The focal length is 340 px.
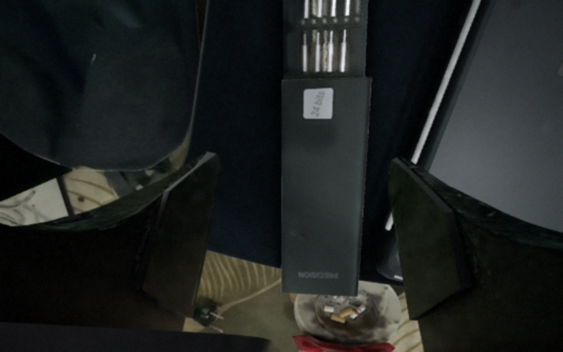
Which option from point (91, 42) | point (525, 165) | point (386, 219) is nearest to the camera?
point (525, 165)

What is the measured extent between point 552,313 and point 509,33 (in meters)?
0.173

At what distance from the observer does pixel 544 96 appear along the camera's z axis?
18.5 cm

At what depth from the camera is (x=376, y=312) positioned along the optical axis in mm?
463

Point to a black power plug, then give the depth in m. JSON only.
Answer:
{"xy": [201, 313], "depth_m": 0.505}

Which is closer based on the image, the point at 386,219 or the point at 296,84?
the point at 296,84

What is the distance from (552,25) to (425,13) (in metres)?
0.064

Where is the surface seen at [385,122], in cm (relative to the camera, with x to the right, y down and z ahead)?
(6.9, -3.5, 22.5)

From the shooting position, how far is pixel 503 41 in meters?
0.179

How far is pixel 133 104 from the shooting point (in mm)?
376

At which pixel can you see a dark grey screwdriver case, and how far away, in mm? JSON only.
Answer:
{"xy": [331, 113], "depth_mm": 213}

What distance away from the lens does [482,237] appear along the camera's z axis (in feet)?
0.249

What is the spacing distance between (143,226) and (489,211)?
91 mm

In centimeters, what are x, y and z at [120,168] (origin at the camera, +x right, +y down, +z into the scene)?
(-20.6, -1.0, 43.2)

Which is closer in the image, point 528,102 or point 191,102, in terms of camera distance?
point 528,102

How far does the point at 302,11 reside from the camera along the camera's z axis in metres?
0.202

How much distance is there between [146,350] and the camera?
3.1 centimetres

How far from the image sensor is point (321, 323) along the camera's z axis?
47.3 cm

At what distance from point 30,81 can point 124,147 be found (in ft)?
0.360
